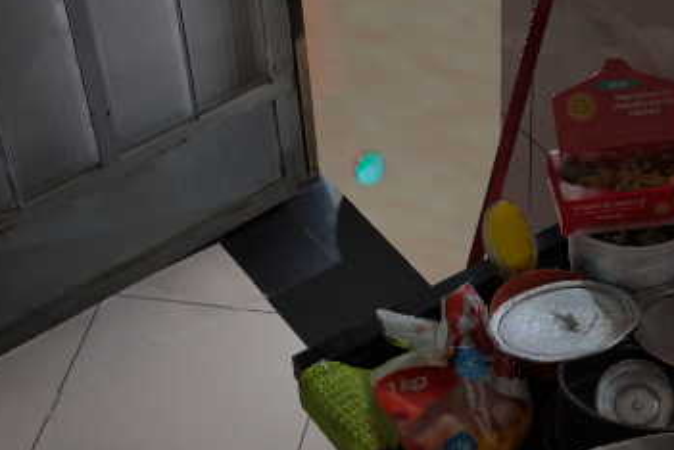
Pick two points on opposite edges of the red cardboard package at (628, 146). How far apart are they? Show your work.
Real size ≈ 22.8 cm
Edge pixels: (619, 58), (638, 228)
Apparent size = sqrt((638 - 619)^2 + (228 - 58)^2) = 171 px
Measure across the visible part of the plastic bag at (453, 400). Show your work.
Real size ≈ 16.6 cm
Edge pixels: (395, 432), (516, 368)
Apparent size = sqrt((516 - 395)^2 + (432 - 368)^2) = 137 px
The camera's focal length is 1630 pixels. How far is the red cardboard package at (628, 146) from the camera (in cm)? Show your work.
Depth = focal length * real size / apparent size = 1630 * 22.8 / 171 = 217.3 cm
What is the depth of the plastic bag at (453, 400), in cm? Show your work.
Depth = focal length * real size / apparent size = 1630 * 16.6 / 137 = 197.5 cm
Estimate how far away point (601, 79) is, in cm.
210.7
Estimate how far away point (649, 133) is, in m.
2.103
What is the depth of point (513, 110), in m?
2.323
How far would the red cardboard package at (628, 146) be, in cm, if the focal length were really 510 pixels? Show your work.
Depth = focal length * real size / apparent size = 510 * 22.8 / 171 = 68.0 cm
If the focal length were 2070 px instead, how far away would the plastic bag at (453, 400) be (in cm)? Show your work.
Depth = focal length * real size / apparent size = 2070 * 16.6 / 137 = 250.8 cm
